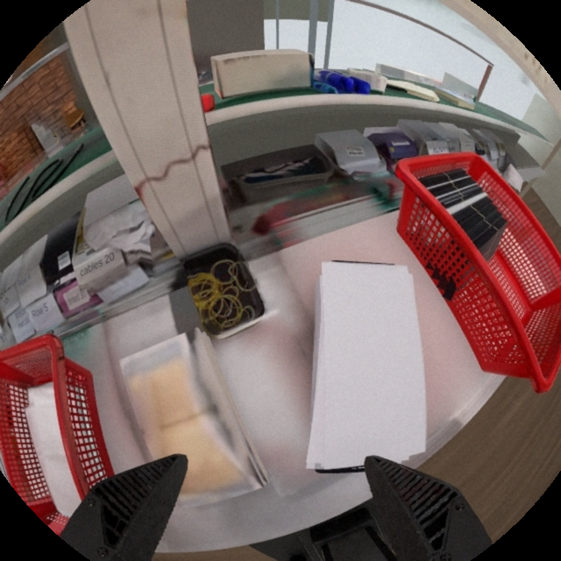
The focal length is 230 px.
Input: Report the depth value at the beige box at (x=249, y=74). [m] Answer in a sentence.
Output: From the viewpoint of this photo, the beige box at (x=249, y=74) is 0.157 m away.
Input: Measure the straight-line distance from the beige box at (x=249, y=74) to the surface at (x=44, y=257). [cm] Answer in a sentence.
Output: Measured in 3D, the distance from the beige box at (x=249, y=74) to the surface at (x=44, y=257) is 38.2 cm.
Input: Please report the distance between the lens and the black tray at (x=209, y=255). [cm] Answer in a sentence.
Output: Seen from the camera, the black tray at (x=209, y=255) lies at a depth of 24.5 cm.
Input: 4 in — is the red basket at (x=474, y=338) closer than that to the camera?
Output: no
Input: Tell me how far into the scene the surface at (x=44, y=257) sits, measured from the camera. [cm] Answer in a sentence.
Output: Relative to the camera, the surface at (x=44, y=257) sits at a depth of 22.9 cm.
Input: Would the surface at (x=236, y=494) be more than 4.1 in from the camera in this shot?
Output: yes
